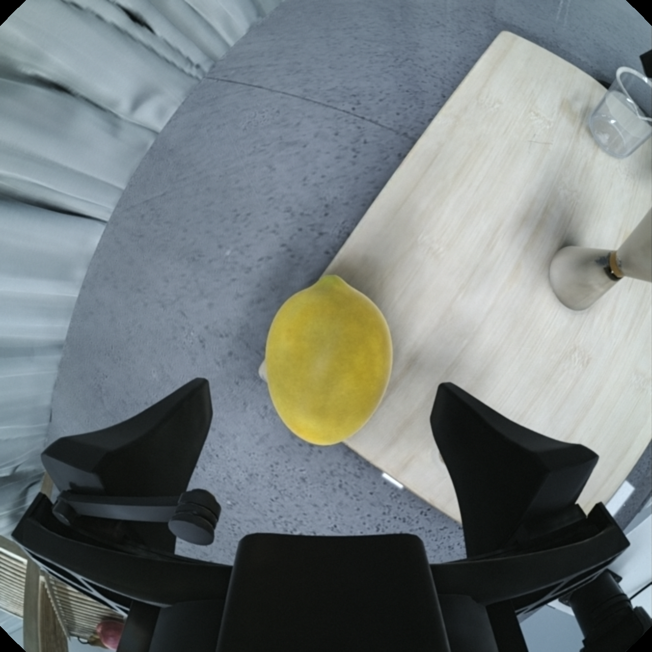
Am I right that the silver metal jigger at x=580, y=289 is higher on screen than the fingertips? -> Yes.
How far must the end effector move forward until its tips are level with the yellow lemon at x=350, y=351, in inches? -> About 0.4 in.
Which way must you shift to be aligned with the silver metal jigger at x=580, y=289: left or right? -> Hmm, right.
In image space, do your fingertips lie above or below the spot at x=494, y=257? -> In the picture, the fingertips are below the spot at x=494, y=257.
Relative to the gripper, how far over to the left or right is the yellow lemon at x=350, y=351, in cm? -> Approximately 1.2 cm right.
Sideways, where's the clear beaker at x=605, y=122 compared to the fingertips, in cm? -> Approximately 19.5 cm right.
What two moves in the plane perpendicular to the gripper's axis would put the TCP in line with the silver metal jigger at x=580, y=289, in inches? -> Move the gripper 5.6 in right and 1.8 in up.
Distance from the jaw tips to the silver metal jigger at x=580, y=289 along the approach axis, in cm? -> It's 2.1 cm.
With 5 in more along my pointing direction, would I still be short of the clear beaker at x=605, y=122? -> no
